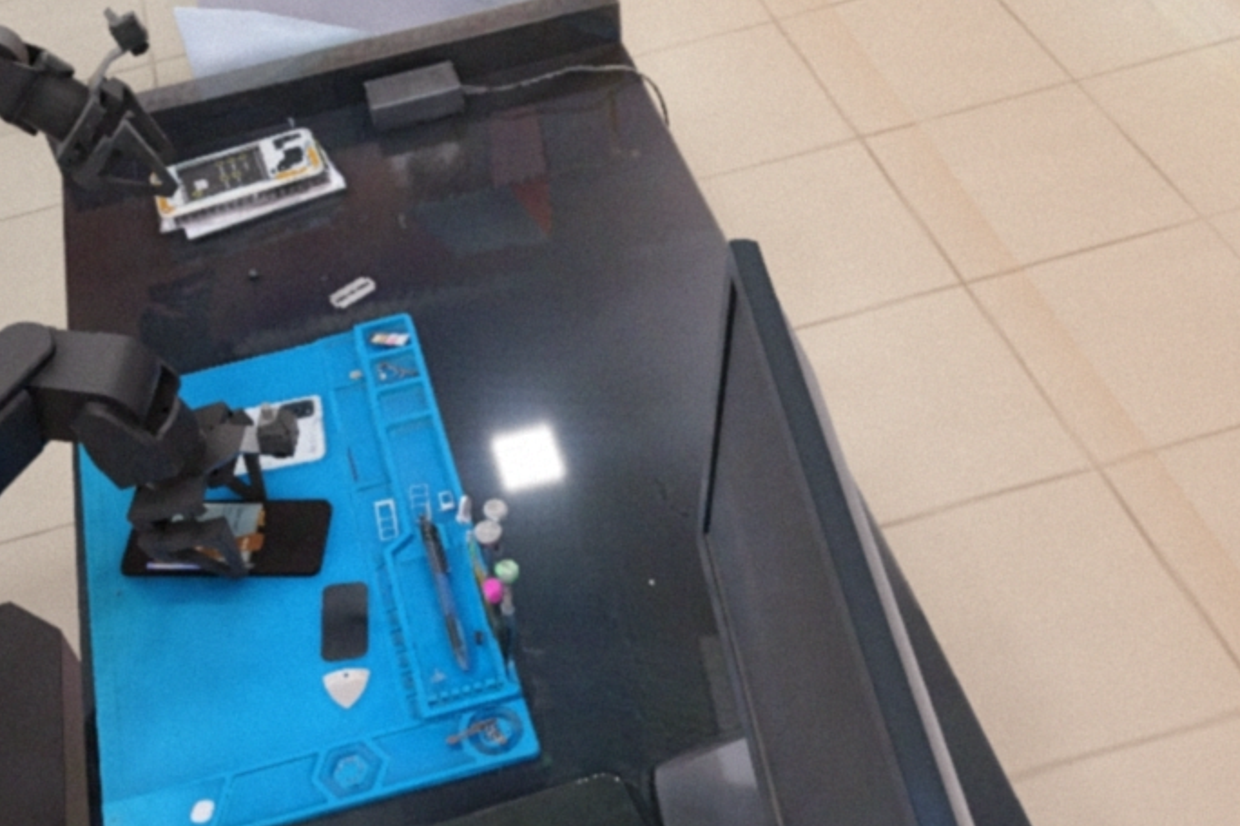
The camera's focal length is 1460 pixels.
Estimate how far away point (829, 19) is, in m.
2.784
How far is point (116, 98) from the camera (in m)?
1.300
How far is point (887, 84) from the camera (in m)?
2.630
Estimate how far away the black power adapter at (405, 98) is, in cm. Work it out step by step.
Real span ≈ 9.4 cm
Edge pixels: (369, 107), (460, 85)
Span in the image = √((460 - 369)² + (107 - 85)²) = 94 px
Depth = focal length × real span / span in the image = 1460 × 9.4 / 94 = 146.0 cm
